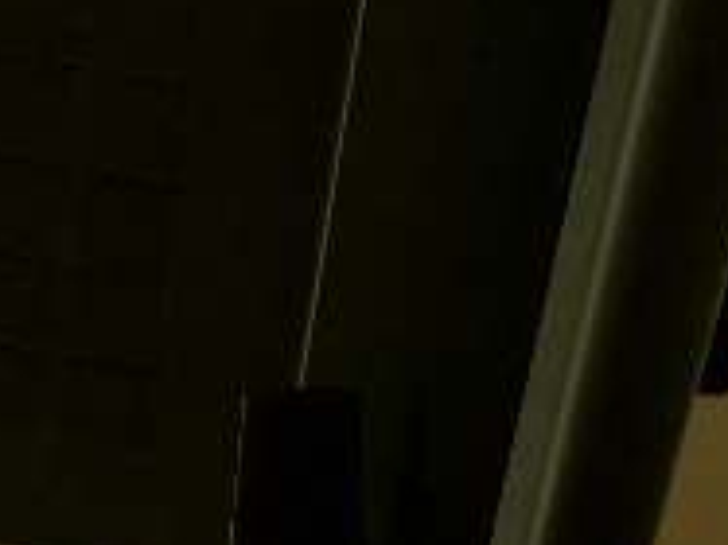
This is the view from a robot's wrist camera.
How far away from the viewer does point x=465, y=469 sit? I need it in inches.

Close to 4.2 inches.

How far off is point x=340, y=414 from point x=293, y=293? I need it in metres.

Close to 0.214 metres.

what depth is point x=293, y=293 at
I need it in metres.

About 0.351 metres from the camera.

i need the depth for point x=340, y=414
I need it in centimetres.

That's 13.7 centimetres.

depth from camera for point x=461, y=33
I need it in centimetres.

Looks like 14.1 centimetres.

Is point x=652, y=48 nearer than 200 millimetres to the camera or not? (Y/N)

Y

